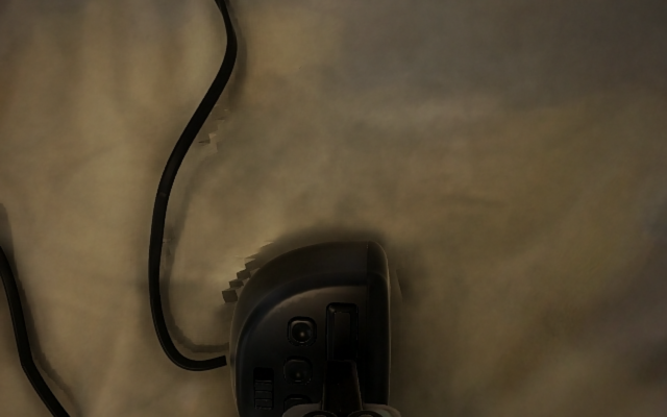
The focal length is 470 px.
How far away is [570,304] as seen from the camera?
8.01 inches

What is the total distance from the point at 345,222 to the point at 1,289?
0.162 meters

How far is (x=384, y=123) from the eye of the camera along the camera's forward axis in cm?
19.3

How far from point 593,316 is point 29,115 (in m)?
0.262

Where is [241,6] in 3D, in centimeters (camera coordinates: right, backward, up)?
(-3.9, -20.0, 8.5)

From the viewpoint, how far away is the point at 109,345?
0.206 metres

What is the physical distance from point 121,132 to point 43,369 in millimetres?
118

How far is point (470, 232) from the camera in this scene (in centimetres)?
20.4

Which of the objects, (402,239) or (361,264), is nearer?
(361,264)

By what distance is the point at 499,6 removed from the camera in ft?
0.623

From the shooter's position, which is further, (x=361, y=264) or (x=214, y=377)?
(x=214, y=377)

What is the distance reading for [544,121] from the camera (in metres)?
0.197

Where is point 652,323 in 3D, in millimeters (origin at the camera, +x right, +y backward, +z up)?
(136, -202, -49)

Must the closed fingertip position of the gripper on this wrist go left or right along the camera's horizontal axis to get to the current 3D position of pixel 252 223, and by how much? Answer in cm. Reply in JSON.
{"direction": "left", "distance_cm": 3.7}

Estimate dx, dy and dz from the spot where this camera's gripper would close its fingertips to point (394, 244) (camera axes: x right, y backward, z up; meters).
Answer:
(0.025, -0.036, 0.049)

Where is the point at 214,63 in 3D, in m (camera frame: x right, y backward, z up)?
(-0.050, -0.200, 0.061)

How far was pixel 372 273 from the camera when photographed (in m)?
0.180

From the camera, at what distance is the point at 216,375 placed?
0.220m

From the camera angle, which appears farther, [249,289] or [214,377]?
[214,377]

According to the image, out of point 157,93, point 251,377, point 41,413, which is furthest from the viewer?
point 41,413

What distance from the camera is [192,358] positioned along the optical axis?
0.702 ft

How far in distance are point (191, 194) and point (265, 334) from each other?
0.066 meters

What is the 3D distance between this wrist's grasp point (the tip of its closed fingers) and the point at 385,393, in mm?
21

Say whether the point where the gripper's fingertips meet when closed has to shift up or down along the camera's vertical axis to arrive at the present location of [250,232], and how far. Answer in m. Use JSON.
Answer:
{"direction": "up", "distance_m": 0.055}

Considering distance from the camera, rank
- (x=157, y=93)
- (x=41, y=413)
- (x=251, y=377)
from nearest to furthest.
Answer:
(x=251, y=377) → (x=157, y=93) → (x=41, y=413)

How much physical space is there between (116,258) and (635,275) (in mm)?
227

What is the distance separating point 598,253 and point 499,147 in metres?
0.063
